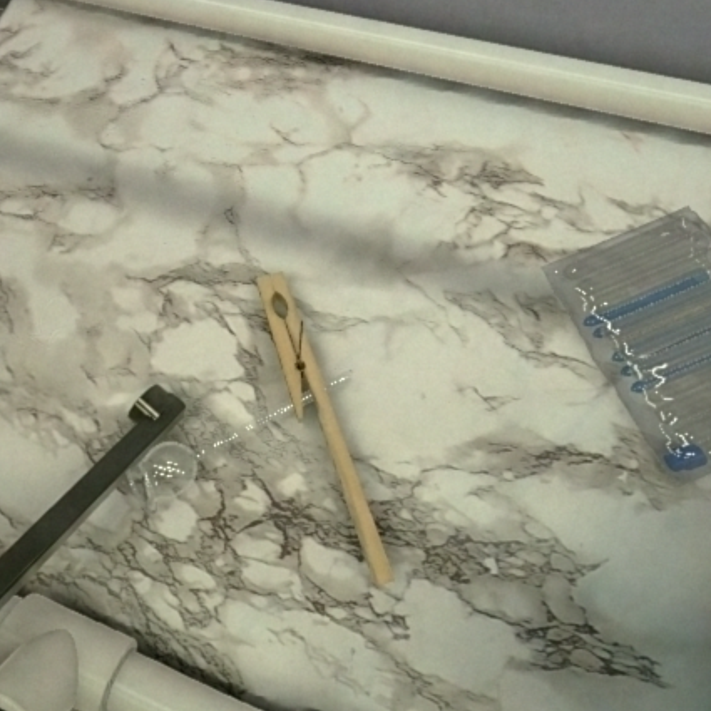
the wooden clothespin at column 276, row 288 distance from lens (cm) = 27.6
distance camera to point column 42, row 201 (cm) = 29.4
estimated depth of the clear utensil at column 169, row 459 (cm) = 23.8
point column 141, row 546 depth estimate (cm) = 25.5
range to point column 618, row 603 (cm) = 26.9
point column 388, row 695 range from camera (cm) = 25.1
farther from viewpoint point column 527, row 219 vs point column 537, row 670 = point column 527, row 219
